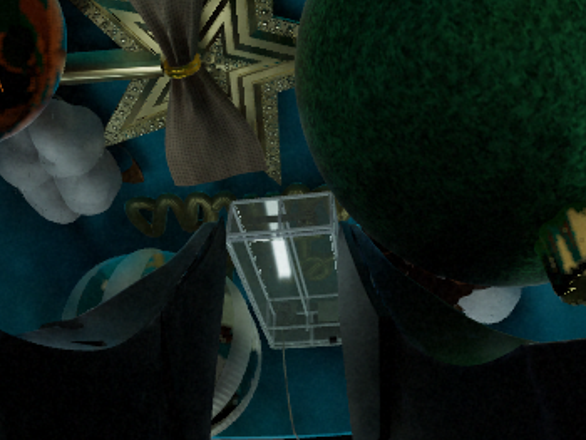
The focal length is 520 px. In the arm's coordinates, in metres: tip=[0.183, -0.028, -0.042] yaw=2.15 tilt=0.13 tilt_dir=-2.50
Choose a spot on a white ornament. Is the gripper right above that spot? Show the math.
White ornament: at (44, 169)
Going straight down, the gripper lands at: (282, 164)
Gap right in the picture ≈ -0.068 m
Gap up in the picture ≈ 0.012 m
Picture right, in the arm's axes = (cos(yaw), sin(yaw)) = (cos(2.15), sin(2.15)) = (-0.547, 0.837)
Picture up, in the arm's axes = (-sin(yaw), cos(yaw)) = (-0.837, -0.547)
Move = gap right · picture right + gap up · picture up = -0.068 · (-0.547, 0.837) + 0.012 · (-0.837, -0.547) = (0.027, -0.063) m
Target = tip + move = (0.183, -0.028) + (0.027, -0.063) = (0.210, -0.091) m
Distance to move = √(0.027² + (-0.063)²) = 0.069 m
Lined up (within 0.02 m)? 0.069 ≥ 0.02, so no
